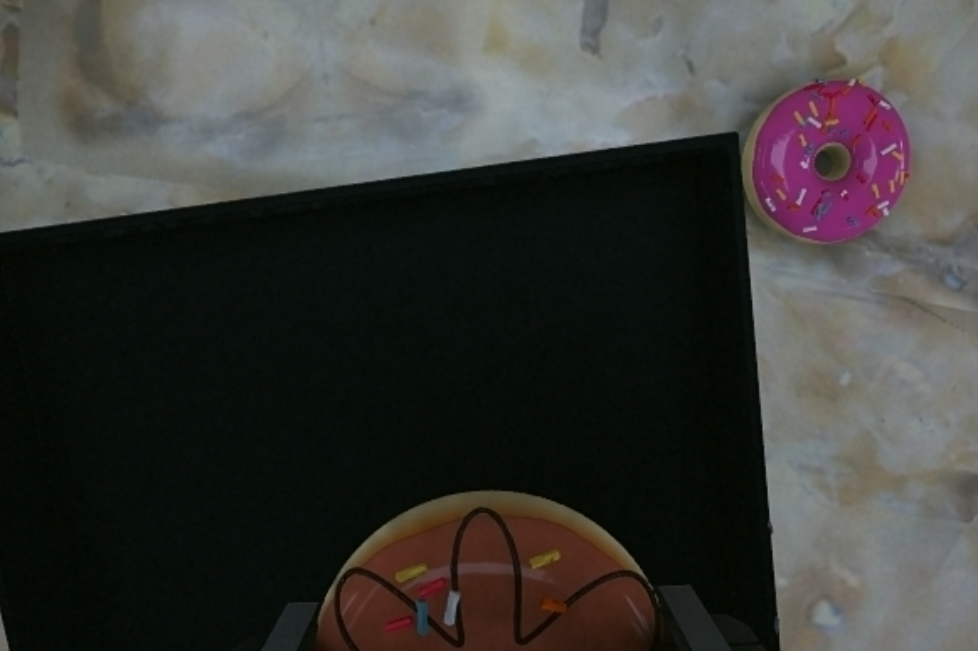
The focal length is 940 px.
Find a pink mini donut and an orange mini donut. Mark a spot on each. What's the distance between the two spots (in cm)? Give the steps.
Pink mini donut: pixel (835, 206), depth ≈ 31.9 cm
Orange mini donut: pixel (458, 564), depth ≈ 13.0 cm
Gap across the image ≈ 15.3 cm
Depth gap = 31.9 - 13.0 = 18.9 cm
Straight-line distance = sqrt(gap across the image^2 + depth gap^2) = sqrt(15.3^2 + 18.9^2) = 24.3 cm
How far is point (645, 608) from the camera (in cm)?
13.4
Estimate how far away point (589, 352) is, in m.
0.20
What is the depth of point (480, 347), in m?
0.20
